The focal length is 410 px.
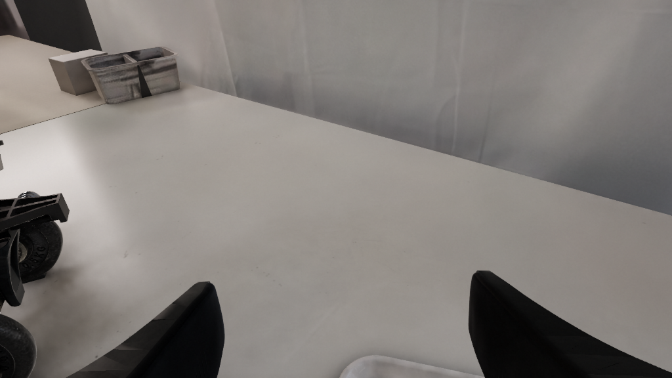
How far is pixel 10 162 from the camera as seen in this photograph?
2.325ft

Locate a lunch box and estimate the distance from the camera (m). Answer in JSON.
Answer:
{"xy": [119, 71], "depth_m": 0.932}

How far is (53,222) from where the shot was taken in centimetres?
43.2

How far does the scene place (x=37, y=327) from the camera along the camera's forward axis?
0.389m

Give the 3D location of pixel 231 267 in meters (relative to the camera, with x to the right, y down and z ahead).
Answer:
(-0.115, 0.087, 0.449)

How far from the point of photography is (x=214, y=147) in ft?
2.364

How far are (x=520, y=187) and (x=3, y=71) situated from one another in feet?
5.073

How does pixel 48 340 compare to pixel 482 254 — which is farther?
pixel 482 254

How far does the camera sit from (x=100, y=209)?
0.565 metres

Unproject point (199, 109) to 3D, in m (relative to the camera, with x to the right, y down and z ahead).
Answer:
(-0.303, -0.175, 0.896)

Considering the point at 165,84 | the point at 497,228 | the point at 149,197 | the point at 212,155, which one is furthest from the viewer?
the point at 165,84

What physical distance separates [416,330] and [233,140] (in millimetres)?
510

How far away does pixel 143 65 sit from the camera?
95.7cm

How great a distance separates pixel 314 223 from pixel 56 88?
3.246 feet

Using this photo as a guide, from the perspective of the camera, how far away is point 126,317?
39.4 cm

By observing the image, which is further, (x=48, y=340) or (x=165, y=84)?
(x=165, y=84)

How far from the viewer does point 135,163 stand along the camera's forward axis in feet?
2.242

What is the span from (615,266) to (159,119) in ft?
2.706
